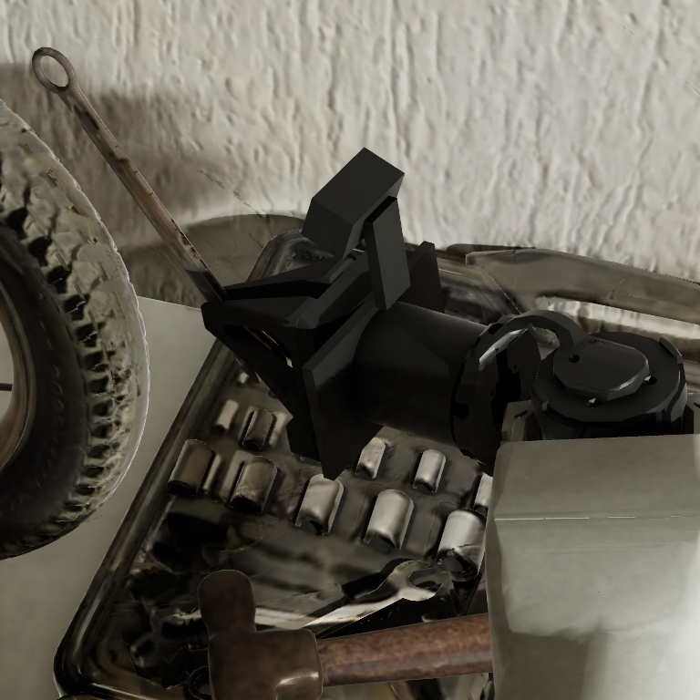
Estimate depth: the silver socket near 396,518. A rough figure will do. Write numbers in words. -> four feet
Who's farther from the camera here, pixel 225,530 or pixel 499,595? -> pixel 225,530
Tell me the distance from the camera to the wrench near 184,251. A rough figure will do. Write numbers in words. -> four feet
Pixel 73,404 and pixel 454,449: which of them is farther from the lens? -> pixel 454,449
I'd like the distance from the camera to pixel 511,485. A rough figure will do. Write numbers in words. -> three feet
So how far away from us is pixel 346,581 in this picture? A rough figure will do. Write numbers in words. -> four feet
